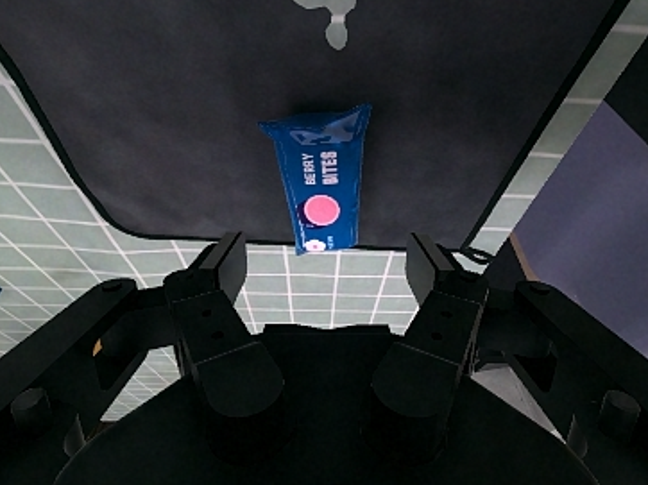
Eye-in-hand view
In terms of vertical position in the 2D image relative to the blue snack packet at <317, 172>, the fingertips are further down.
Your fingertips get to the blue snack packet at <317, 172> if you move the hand 0.005 meters to the left, 0.026 meters up and 0.046 meters forward.
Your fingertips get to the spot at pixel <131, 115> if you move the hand 0.112 meters to the left, 0.055 meters up and 0.067 meters forward.
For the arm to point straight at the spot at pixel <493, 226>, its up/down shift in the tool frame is 0.032 meters down.
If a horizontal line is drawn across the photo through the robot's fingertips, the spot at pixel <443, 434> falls below it.
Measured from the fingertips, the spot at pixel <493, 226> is 0.181 meters away.
